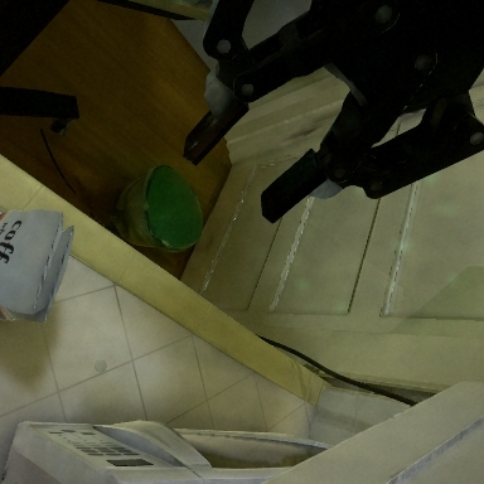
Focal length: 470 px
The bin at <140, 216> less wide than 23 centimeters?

nope

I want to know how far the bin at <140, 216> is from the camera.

152.1 centimeters from the camera.

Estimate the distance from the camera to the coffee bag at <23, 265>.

That's 43.0 centimeters.

